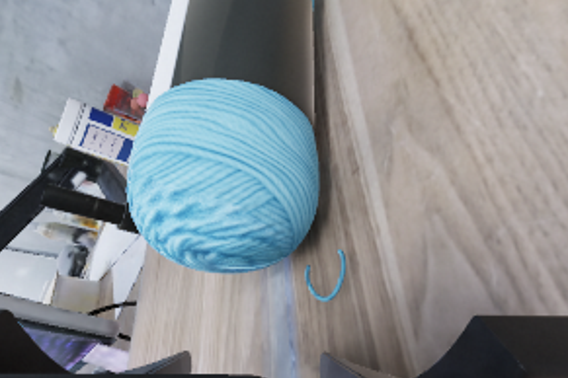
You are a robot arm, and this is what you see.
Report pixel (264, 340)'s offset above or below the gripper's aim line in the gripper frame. The TCP, moving up or down in gripper coordinates to center on pixel (264, 340), needs to go 3 centimeters down.
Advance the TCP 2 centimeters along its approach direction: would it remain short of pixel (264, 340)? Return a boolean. true
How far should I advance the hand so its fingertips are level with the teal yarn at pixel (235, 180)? Moving straight along its axis, the tool tip reaches the level of the teal yarn after 3 centimeters.
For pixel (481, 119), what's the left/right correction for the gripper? I need to move sideways to line up with pixel (481, 119), and the move is 10 centimeters to the right.
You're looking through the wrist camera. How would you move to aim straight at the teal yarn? Pointing the fingers straight at the teal yarn calls for a shift of 1 centimeter to the left and 8 centimeters up.
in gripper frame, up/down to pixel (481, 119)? Looking through the wrist camera, the vertical separation between the gripper's forward line and pixel (481, 119) is 10 centimeters up.
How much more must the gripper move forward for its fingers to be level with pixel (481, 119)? Measured along the approach axis, the fingertips are short of pixel (481, 119) by 3 centimeters.
